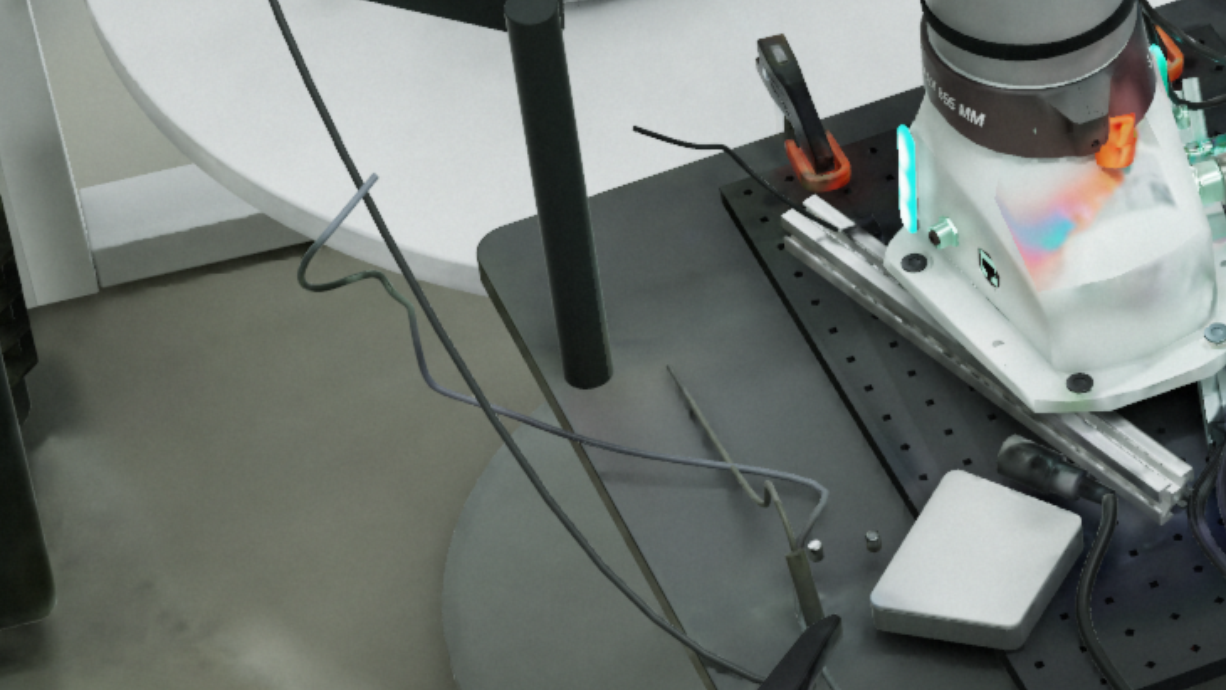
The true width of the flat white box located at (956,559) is 0.08 metres.
